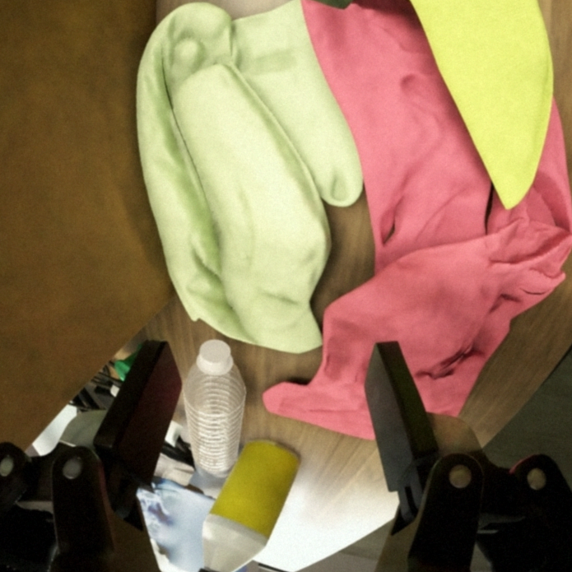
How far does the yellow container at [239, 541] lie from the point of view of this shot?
Somewhere near 24.5cm.
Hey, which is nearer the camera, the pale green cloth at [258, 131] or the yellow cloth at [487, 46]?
The yellow cloth is nearer.
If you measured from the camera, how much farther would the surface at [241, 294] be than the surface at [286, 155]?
9.0cm behind.
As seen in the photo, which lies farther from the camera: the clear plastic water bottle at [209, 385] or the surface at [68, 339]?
That would be the clear plastic water bottle at [209, 385].
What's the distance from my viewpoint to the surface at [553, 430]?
101.0cm or so.
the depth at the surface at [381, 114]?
Depth: 12.4cm.
